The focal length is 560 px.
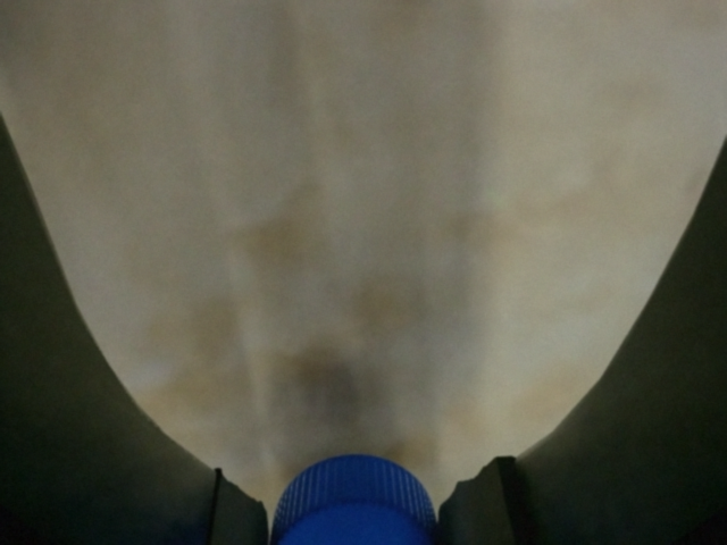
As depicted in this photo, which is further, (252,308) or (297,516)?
(252,308)

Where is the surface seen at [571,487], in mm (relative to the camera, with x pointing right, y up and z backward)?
(18, -19, -48)

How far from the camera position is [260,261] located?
11.2 centimetres

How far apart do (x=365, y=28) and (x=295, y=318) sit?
2.24 inches

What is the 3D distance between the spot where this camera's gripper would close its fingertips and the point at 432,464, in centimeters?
2.5

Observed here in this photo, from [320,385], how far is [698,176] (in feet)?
0.28

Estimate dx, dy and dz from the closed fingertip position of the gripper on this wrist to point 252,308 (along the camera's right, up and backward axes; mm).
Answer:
(-22, 33, -10)

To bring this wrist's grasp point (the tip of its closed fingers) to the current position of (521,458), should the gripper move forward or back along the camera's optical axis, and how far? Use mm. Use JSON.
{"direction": "back", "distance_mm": 42}

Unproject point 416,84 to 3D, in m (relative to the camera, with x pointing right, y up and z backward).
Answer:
(0.010, 0.035, -0.103)

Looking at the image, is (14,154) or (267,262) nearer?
(14,154)

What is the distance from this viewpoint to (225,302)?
0.374ft

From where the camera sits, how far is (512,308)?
114 mm

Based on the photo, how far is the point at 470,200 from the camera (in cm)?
10.9

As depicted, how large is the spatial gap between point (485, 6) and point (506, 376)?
0.237 ft

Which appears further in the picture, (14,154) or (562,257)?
(562,257)

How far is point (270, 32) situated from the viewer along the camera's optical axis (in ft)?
0.33

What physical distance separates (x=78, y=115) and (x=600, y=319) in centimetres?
11.0

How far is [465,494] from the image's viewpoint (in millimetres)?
81

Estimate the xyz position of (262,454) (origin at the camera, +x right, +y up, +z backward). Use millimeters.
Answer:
(-22, -40, -123)

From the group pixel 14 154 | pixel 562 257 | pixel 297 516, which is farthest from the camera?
pixel 562 257

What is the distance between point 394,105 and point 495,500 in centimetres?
7.0

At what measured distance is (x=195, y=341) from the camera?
116 mm

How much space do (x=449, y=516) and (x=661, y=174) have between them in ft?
0.24

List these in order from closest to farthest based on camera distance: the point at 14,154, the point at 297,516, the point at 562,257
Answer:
the point at 14,154, the point at 297,516, the point at 562,257

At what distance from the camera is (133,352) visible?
4.61 inches

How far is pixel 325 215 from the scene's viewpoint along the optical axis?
0.11 meters

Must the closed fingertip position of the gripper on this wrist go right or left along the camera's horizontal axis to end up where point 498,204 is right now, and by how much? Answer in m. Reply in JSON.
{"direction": "right", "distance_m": 0.027}
